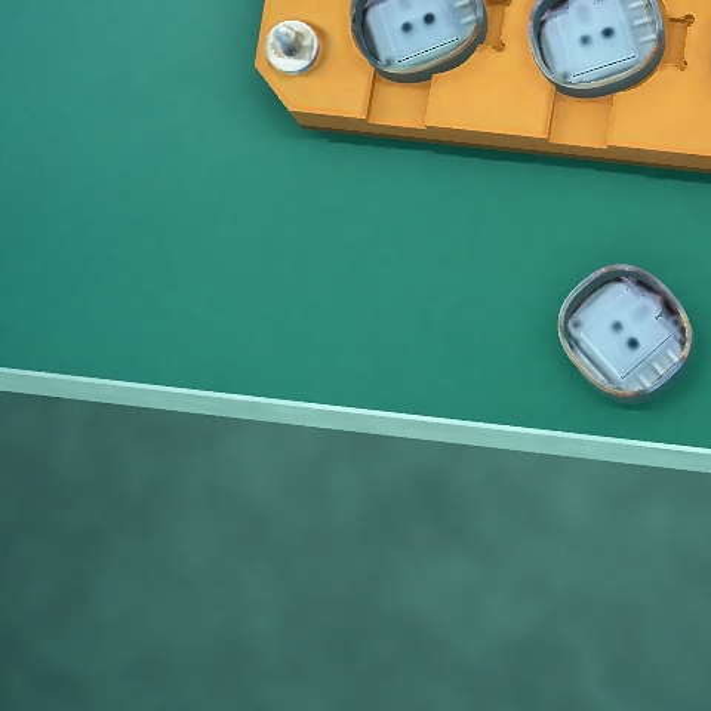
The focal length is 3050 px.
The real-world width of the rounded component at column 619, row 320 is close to 0.030 m.
